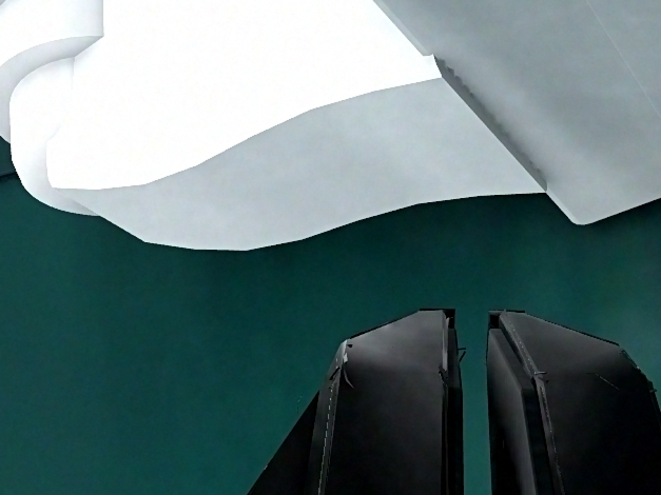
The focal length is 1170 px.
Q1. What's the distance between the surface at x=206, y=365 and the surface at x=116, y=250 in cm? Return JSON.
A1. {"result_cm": 4.2}

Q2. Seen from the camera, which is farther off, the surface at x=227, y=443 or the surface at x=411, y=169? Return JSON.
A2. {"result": "surface at x=227, y=443"}

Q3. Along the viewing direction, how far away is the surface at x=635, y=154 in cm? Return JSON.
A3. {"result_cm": 18.5}

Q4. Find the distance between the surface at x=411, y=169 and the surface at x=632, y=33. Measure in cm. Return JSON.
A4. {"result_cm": 4.3}

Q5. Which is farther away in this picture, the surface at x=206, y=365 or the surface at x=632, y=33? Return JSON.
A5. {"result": "surface at x=206, y=365"}

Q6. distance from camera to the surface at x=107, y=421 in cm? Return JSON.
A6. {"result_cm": 26.3}

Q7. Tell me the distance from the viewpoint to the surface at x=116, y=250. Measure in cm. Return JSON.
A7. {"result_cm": 27.7}

